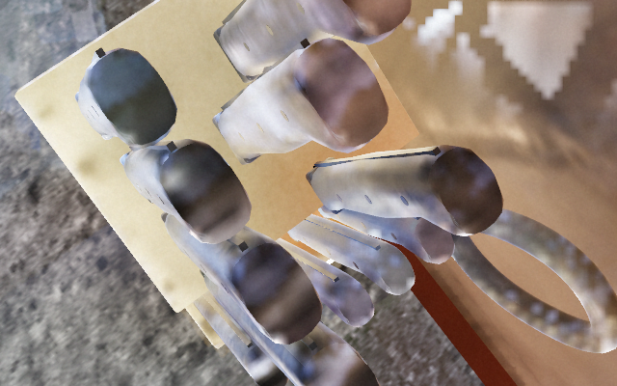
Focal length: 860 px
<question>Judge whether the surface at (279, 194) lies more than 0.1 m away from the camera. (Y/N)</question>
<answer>Y</answer>
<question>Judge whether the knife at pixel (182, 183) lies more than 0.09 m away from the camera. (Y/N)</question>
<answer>Y</answer>
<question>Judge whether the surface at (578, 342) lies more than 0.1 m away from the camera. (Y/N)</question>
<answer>Y</answer>
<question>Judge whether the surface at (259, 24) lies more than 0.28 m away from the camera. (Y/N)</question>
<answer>N</answer>
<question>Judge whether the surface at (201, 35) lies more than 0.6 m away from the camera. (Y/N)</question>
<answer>N</answer>
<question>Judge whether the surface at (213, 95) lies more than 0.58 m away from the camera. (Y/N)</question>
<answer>N</answer>
